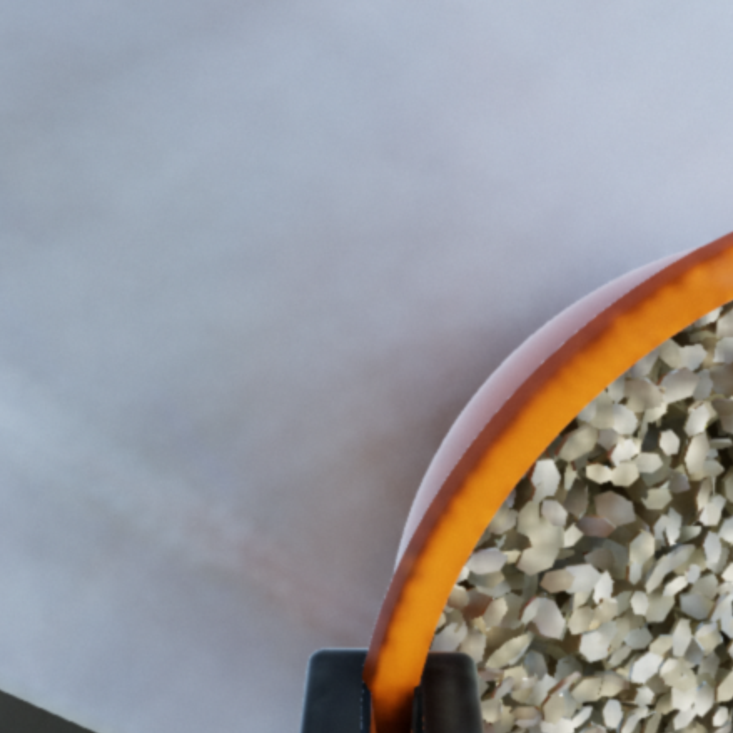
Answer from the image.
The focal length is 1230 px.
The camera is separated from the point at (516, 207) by 6.8 inches.
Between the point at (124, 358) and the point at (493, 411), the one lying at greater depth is the point at (124, 358).
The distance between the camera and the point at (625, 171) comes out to 6.9 inches.
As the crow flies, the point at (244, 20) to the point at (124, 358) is 1.8 inches.
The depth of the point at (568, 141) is 6.7 inches.
